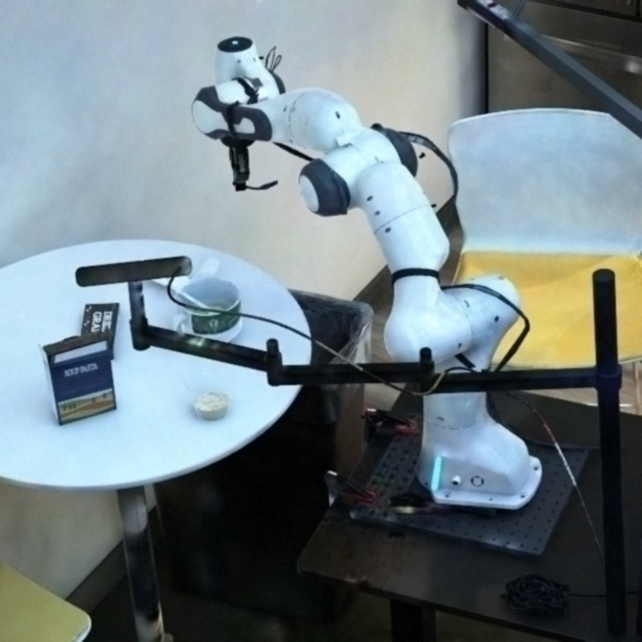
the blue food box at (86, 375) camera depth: 3.58 metres
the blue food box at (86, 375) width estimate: 0.12 metres
